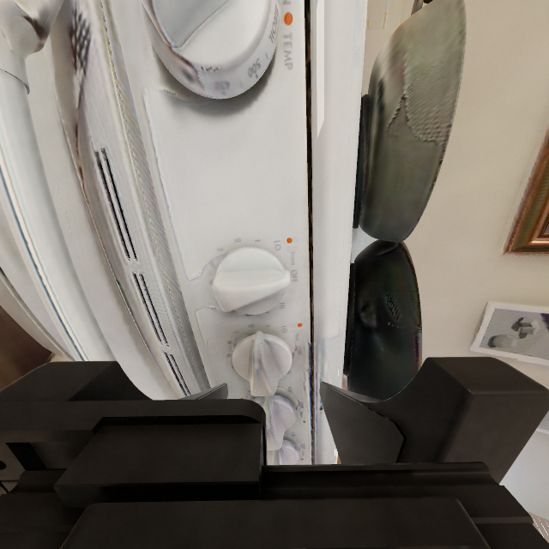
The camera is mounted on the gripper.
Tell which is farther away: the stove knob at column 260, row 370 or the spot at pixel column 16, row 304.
spot at pixel column 16, row 304
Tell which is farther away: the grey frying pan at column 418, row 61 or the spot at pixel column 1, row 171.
grey frying pan at column 418, row 61
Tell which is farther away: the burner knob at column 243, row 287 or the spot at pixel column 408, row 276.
spot at pixel column 408, row 276
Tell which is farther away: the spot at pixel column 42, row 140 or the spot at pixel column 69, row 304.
spot at pixel column 42, row 140
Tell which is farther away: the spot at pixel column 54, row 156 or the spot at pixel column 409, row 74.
spot at pixel column 54, row 156
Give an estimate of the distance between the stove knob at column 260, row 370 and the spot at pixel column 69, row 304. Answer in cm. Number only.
12.3
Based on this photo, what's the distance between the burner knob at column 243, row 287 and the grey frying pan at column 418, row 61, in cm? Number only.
19.1
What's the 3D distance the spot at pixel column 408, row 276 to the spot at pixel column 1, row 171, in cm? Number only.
29.2
